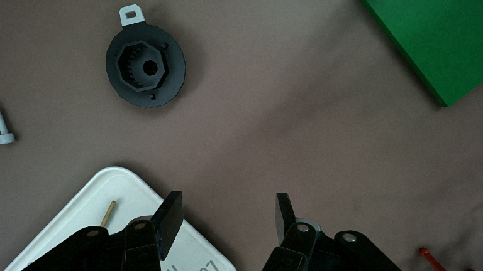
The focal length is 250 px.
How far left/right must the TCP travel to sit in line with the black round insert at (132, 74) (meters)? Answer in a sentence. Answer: The horizontal offset in the image from the tool tip to the black round insert at (132, 74) is 0.108m left.
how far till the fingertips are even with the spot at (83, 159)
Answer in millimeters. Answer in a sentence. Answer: Projected onto the approach axis, the distance from the fingertips to the spot at (83, 159) comes to 134mm.
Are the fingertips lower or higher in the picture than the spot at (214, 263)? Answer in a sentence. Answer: In the picture, the fingertips appear higher than the spot at (214, 263).
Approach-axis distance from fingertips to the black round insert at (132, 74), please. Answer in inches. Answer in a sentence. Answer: Only counting the approach direction, the black round insert at (132, 74) is forward of the fingertip plane by 4.5in.
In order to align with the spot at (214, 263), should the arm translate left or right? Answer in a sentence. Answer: To center on the spot at (214, 263), the arm must translate left.
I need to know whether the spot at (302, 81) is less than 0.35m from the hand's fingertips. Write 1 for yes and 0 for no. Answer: 1
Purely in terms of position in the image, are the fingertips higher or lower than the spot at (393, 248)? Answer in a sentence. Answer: The fingertips are higher in the image.
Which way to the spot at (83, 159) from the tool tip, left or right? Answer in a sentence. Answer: Compared with the jaws, the spot at (83, 159) is off to the left.
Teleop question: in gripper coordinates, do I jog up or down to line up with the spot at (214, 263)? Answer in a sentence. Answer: In the end effector's frame, the vertical direction toward the spot at (214, 263) is down.
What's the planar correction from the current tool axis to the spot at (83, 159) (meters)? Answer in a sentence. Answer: The alignment correction needed for the spot at (83, 159) in the end effector's frame is 0.186m left and 0.015m down.
